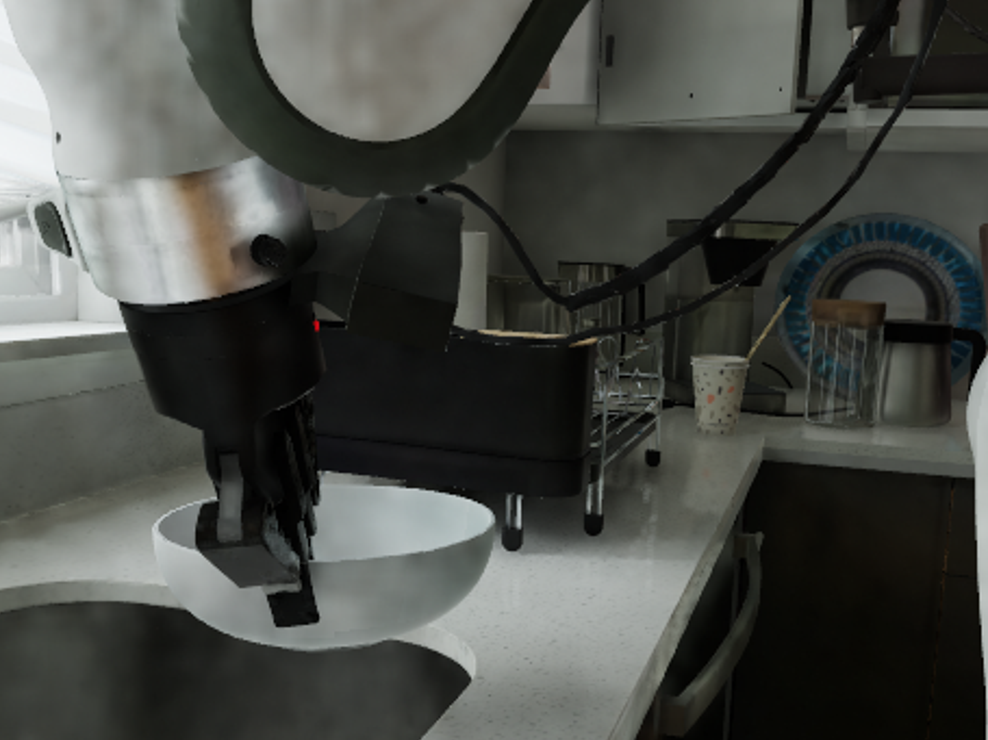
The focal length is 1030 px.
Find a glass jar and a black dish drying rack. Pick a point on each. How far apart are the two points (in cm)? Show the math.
Glass jar: pixel (850, 335), depth ≈ 162.1 cm
Black dish drying rack: pixel (439, 469), depth ≈ 91.5 cm
Offset across the image ≈ 57.8 cm
Depth offset = 162.1 − 91.5 = 70.6 cm
Total distance = √(offset across the image² + depth offset²) = √(57.8² + 70.6²) = 91.2 cm
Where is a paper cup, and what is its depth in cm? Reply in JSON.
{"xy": [719, 409], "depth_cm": 153.4}
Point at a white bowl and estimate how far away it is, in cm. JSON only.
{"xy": [400, 584], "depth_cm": 50.4}
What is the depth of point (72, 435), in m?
1.023
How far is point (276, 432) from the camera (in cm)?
44.2
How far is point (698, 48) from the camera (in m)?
1.652
